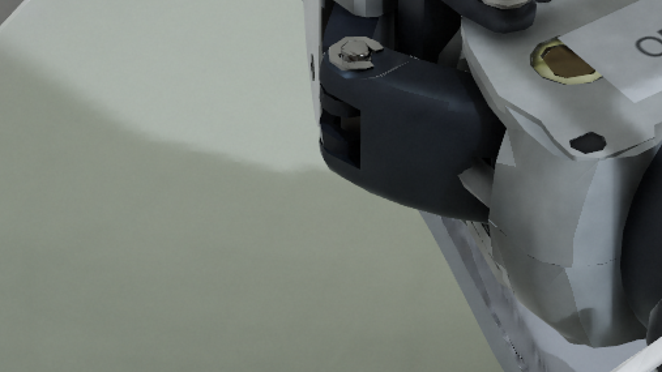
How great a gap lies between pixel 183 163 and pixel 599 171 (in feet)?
1.488

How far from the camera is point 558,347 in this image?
0.976 metres

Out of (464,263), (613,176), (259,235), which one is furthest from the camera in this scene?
(259,235)

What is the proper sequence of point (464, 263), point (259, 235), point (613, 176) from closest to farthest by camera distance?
point (613, 176), point (464, 263), point (259, 235)

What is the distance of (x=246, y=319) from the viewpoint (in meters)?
1.134

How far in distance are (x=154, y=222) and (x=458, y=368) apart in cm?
8.6

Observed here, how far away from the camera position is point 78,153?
1182mm

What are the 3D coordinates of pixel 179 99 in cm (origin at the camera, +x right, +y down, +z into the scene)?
(-3.8, -2.1, 120.6)

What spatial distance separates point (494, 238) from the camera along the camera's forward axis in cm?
75.5

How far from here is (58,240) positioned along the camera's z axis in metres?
1.151

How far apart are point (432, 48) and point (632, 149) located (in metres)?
0.053

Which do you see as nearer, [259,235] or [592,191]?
[592,191]

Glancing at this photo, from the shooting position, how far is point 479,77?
0.756 meters

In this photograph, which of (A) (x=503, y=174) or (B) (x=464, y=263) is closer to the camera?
(A) (x=503, y=174)

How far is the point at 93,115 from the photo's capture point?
1.196 metres

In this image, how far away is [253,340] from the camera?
1128 millimetres

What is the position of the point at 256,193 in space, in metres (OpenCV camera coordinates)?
(-0.018, 0.002, 1.176)

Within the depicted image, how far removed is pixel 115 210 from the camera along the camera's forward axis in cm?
116.4

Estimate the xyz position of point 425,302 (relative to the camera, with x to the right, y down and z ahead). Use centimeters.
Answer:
(2.2, 2.7, 114.8)

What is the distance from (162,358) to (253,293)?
3.5 centimetres

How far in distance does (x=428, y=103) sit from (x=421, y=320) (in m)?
0.385

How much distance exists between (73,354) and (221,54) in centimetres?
13.5

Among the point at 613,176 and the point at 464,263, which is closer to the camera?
the point at 613,176
